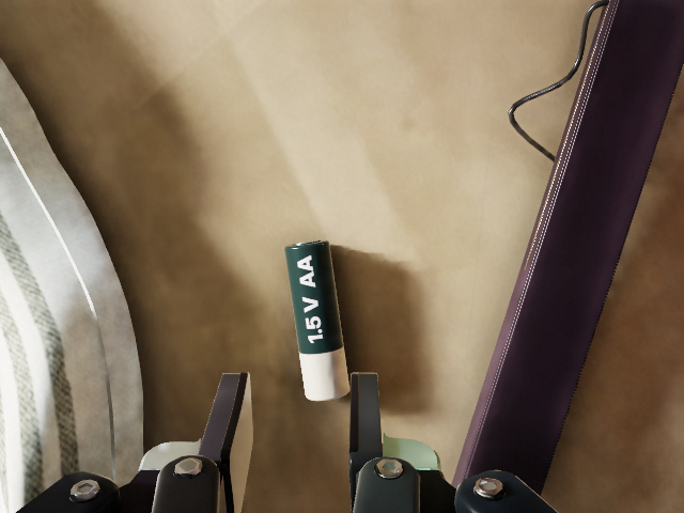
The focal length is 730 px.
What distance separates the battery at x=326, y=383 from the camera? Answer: 22.3 centimetres
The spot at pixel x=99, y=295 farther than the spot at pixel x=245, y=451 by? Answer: 3.1 centimetres
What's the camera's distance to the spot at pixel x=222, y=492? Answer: 14.9 centimetres
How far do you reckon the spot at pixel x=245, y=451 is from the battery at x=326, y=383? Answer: 5.3 centimetres
